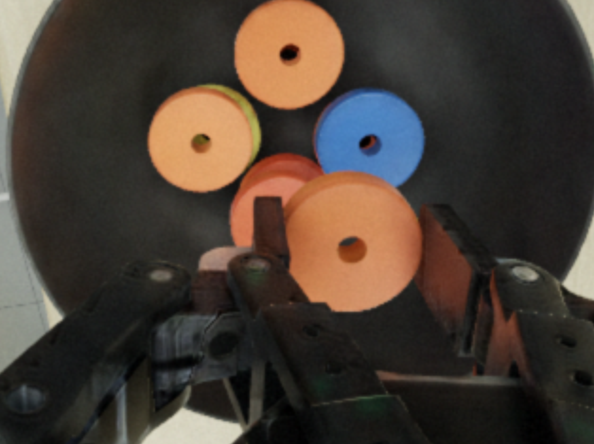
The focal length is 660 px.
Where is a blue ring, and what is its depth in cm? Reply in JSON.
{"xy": [349, 116], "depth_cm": 22.7}
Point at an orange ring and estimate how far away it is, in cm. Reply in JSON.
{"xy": [271, 17], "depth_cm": 21.6}
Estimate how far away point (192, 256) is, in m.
0.258
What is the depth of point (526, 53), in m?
0.204
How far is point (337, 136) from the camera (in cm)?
22.9
